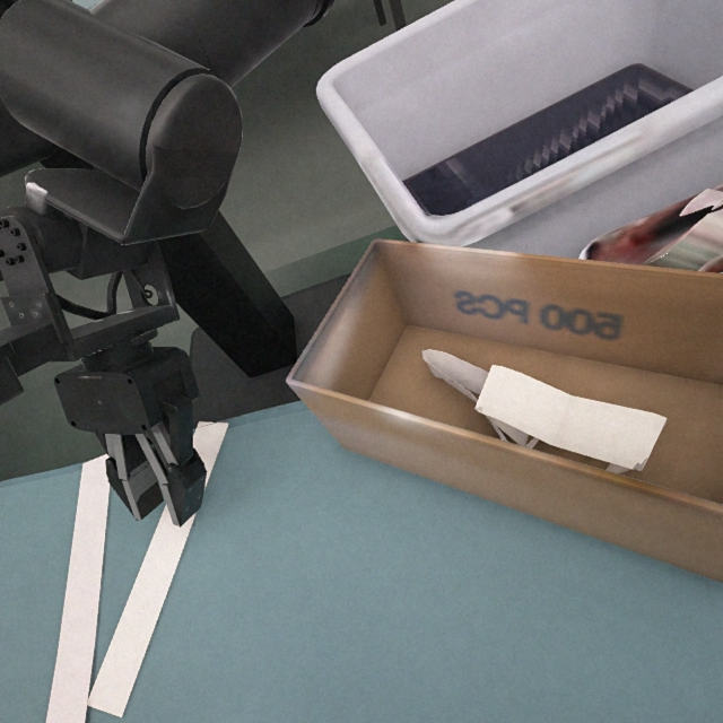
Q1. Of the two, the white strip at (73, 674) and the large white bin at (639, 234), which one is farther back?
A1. The large white bin.

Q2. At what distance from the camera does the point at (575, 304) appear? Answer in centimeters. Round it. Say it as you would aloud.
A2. Thirty-three centimetres.

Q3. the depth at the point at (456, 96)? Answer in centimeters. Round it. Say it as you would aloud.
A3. One hundred centimetres.

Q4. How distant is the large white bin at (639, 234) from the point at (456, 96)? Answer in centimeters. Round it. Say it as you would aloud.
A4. Fifty-five centimetres.

